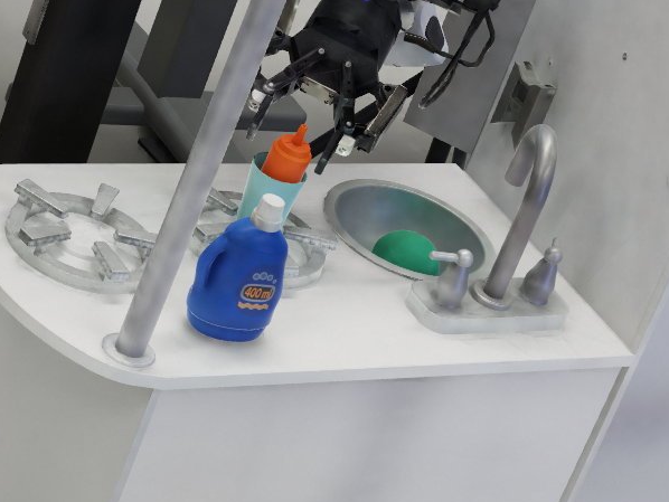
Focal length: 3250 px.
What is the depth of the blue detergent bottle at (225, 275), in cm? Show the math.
Actual size ≈ 7.5 cm
Edges: (195, 267), (281, 292)
Size in the image = √((281 − 195)² + (292 − 267)²) = 90 px
Depth = focal length × actual size ÷ size in the image = 3250 × 7.5 ÷ 90 = 270.8 cm
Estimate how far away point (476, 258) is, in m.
2.939
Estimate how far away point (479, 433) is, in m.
2.831
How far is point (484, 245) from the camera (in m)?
2.935
